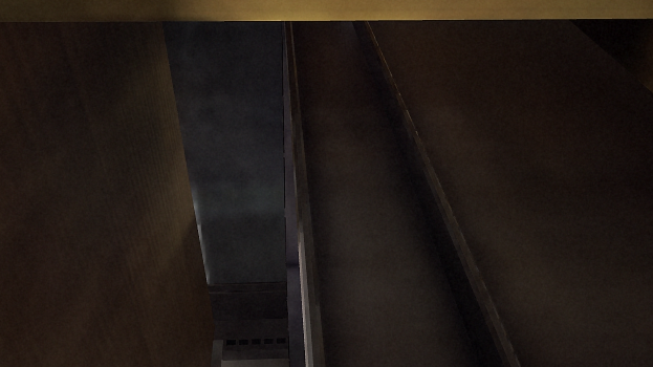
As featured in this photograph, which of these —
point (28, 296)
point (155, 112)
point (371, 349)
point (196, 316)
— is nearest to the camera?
point (371, 349)

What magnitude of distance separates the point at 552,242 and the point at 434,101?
9.5 cm

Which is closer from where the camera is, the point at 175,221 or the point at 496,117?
the point at 496,117

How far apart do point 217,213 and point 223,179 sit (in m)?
0.076

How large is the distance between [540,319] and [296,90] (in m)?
0.121

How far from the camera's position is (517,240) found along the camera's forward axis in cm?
16.4

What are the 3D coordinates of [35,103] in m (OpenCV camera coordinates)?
(-0.177, -0.049, 0.296)

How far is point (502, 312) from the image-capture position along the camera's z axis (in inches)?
5.55

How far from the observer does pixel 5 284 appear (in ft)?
0.858

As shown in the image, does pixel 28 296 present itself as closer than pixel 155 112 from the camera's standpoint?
Yes

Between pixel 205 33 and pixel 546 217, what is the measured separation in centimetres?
58.1

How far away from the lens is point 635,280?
0.152 m

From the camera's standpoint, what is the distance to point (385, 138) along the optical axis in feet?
0.659

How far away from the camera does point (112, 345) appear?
42.3 cm

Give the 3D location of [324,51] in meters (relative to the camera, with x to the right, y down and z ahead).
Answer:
(-0.001, -0.070, 0.267)

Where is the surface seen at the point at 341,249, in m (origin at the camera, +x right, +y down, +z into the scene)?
(0.004, 0.020, 0.152)

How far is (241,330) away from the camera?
102.7 cm

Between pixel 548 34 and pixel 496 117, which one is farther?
pixel 548 34

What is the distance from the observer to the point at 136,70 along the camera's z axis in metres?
0.508

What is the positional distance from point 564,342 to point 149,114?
1.666 ft

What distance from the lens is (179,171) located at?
712mm

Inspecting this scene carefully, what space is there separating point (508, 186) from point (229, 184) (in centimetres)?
67.9

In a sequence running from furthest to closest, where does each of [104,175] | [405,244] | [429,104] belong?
1. [104,175]
2. [429,104]
3. [405,244]
